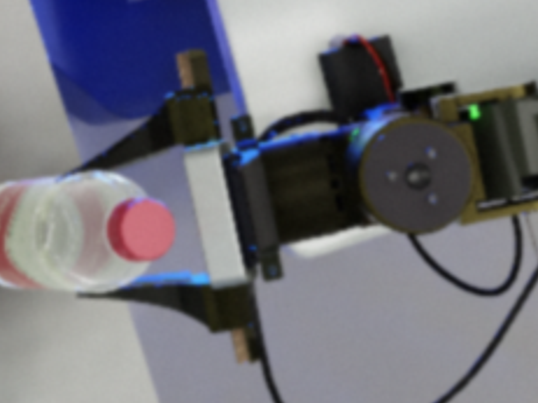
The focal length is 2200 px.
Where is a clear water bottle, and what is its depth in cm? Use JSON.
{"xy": [45, 248], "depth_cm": 117.7}
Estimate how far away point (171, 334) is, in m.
2.15
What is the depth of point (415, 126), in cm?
113.1
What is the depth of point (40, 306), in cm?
133.2
